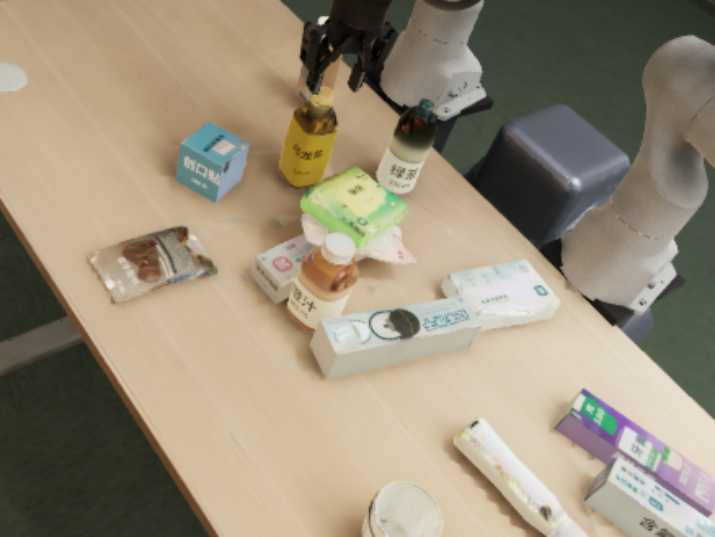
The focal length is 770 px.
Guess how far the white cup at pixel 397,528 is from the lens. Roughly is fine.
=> About 88 centimetres.
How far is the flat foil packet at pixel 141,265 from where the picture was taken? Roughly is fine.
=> Close to 101 centimetres.
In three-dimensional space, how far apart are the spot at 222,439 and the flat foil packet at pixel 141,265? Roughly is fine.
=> I'd say 26 centimetres.
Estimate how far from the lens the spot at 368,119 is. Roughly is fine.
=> 139 centimetres.
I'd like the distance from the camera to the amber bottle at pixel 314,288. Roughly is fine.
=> The depth is 97 centimetres.
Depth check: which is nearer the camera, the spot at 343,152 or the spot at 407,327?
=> The spot at 407,327 is closer.
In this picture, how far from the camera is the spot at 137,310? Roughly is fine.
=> 98 centimetres from the camera.
